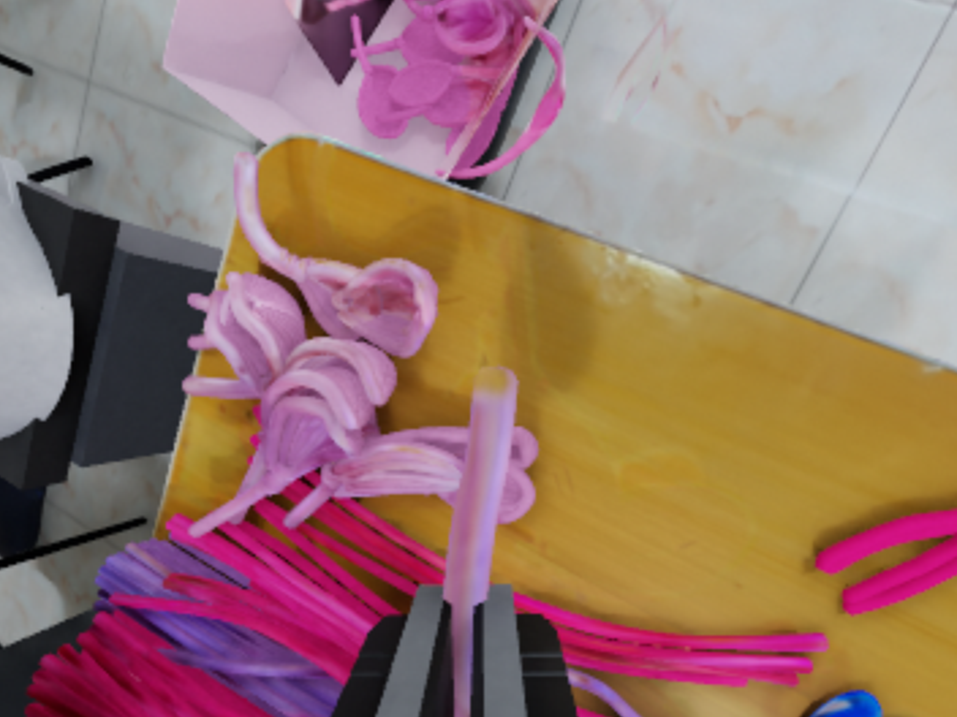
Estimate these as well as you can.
Operator: How far back from the lens is the hot pink pipe cleaner at (602, 628), in cm?
Robot: 22 cm
Operator: Please report the left/right offset of the hot pink strand at (292, 587) from the gripper. In cm, please.
Robot: 9 cm to the left
Operator: Determine if the hot pink pipe cleaner at (602, 628) is positioned left of the end effector. Reply YES or NO.
Robot: NO
